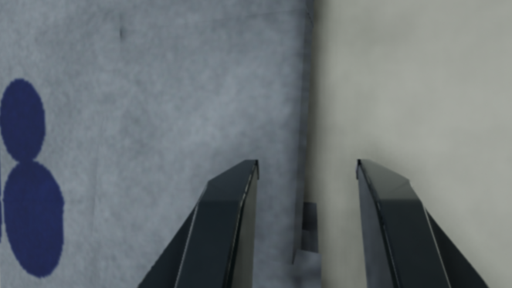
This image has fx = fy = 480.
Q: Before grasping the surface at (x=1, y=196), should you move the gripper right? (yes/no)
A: No
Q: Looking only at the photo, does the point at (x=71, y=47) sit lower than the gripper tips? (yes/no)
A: No
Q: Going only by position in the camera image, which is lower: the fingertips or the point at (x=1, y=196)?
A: The point at (x=1, y=196)
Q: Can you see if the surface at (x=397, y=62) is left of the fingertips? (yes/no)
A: No
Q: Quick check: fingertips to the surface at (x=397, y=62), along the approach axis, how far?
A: 2.4 cm
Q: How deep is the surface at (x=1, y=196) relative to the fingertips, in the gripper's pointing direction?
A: 6.4 cm
